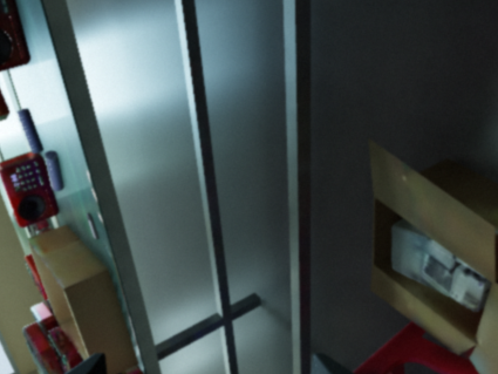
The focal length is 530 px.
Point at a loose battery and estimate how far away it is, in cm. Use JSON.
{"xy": [29, 129], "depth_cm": 79.5}
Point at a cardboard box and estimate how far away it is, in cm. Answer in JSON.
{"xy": [73, 281], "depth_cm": 74.1}
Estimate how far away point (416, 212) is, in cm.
91.1
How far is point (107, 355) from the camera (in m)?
0.800
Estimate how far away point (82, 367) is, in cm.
13.2
